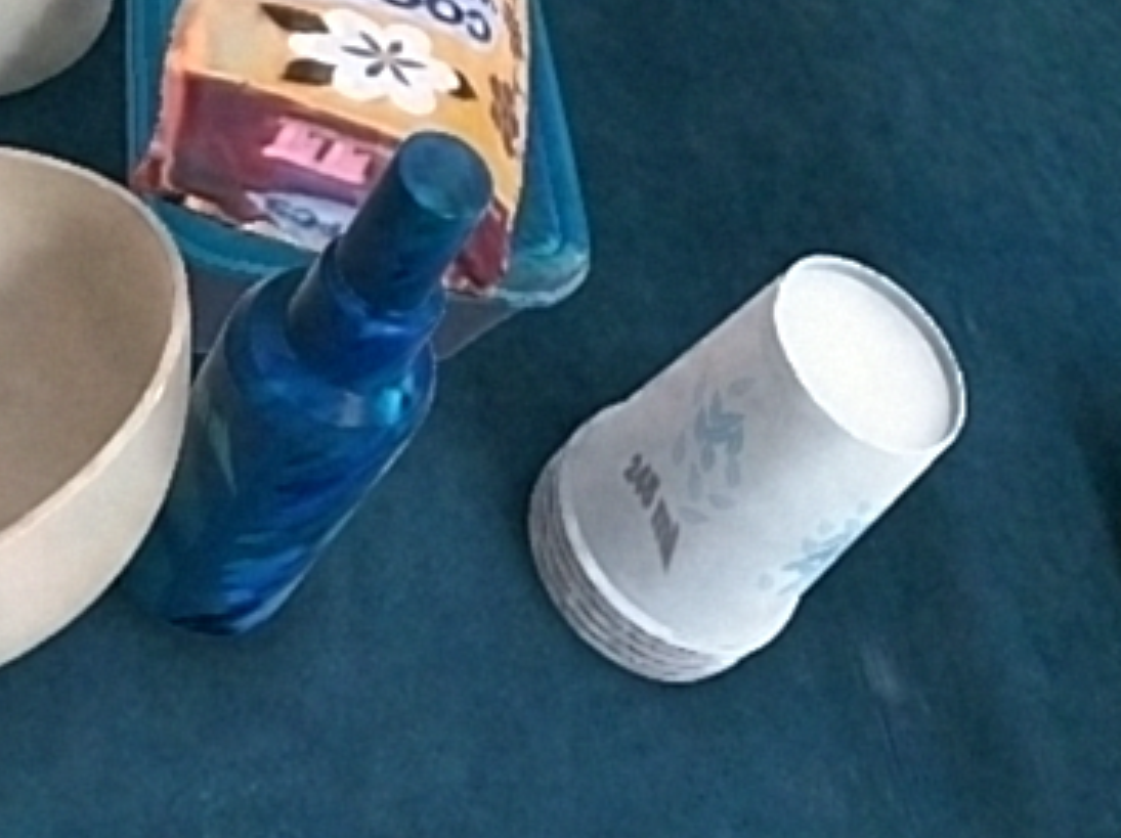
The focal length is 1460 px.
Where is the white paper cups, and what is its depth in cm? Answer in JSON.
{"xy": [698, 566], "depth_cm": 34.7}
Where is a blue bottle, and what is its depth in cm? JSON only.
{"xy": [241, 508], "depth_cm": 27.3}
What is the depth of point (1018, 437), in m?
0.512
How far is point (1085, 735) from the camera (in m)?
0.445
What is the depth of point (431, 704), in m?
0.344
